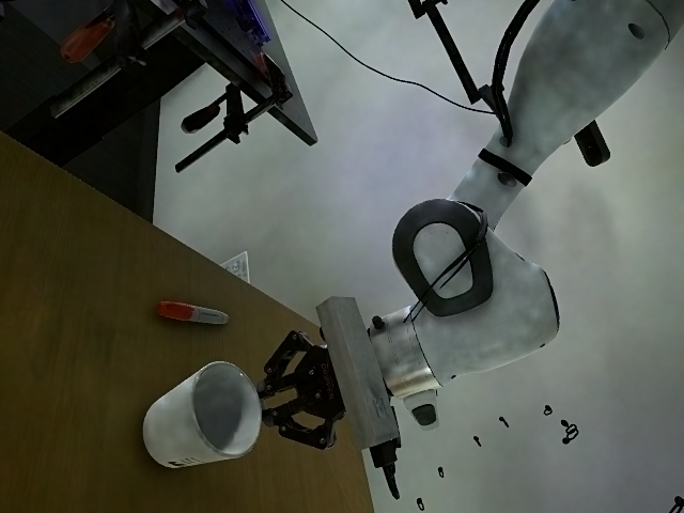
How much farther off is pixel column 233, row 161 than the white cup at column 174, row 434?
Answer: around 1150 millimetres
Of pixel column 599, row 496 and pixel column 3, row 463, which sits deeper in the scene?
Answer: pixel column 599, row 496
need distance the white cup at column 174, row 434 to the marker at column 201, row 314
Answer: around 214 millimetres
